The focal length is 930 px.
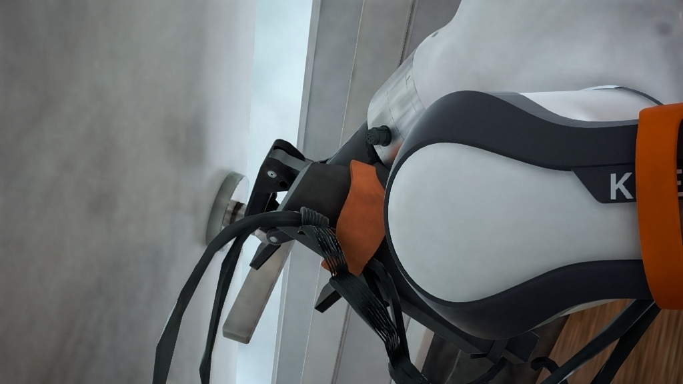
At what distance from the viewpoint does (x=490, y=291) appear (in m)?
0.347

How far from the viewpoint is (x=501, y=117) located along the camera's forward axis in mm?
344

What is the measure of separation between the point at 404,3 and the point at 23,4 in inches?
12.48

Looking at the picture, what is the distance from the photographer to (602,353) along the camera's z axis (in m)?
1.853

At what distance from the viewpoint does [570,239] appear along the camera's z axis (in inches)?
12.69

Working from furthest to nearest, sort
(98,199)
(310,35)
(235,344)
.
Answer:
(235,344) > (310,35) > (98,199)

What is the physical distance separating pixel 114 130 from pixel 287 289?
0.465 m

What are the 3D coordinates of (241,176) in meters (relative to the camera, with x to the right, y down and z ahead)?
(-0.082, -0.013, 0.755)

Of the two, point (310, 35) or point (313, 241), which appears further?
point (310, 35)

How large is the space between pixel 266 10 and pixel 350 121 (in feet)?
0.829

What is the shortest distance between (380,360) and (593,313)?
108.5 cm

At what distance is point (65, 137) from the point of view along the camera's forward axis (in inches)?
16.79

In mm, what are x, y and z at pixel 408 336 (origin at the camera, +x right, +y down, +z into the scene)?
(66, 142, 909)

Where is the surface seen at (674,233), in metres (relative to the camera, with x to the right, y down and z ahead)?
(0.105, 0.013, 0.292)

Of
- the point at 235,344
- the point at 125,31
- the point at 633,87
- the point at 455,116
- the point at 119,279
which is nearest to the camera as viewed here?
the point at 455,116

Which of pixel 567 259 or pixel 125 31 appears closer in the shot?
pixel 567 259

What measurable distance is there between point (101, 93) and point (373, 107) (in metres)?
0.149

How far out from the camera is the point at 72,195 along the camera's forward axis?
45.4 cm

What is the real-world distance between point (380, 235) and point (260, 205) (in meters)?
0.149

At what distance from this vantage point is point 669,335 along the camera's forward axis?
1.900 metres

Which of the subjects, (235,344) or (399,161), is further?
(235,344)

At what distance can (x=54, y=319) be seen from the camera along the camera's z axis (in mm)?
480

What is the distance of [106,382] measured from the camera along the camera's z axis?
1.972 feet
